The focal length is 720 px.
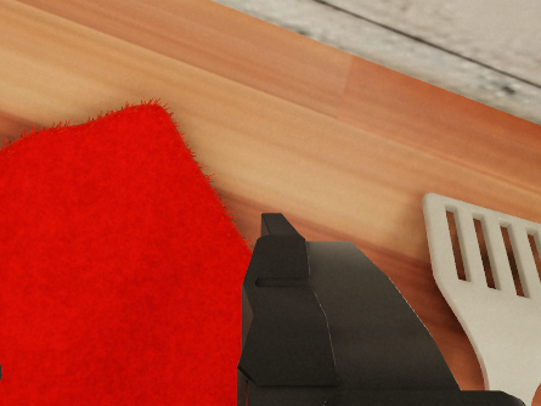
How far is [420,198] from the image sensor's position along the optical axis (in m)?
0.175

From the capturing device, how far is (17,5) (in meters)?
0.166

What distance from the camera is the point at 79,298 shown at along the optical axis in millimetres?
139

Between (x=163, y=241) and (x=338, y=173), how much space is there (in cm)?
4.8

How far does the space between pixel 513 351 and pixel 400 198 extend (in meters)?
0.044

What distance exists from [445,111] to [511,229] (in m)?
0.034

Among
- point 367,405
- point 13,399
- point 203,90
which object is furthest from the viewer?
point 203,90

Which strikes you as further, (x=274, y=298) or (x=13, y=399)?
(x=13, y=399)

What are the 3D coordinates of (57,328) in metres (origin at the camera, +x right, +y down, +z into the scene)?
(-0.041, 0.024, 0.136)

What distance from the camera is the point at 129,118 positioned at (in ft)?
0.505

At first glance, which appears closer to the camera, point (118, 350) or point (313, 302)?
point (313, 302)

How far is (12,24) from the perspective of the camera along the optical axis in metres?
0.164

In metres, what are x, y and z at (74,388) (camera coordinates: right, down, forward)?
(-0.037, 0.035, 0.135)

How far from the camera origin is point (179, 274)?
147 mm

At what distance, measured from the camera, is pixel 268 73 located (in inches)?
6.96

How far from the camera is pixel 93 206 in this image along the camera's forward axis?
146mm
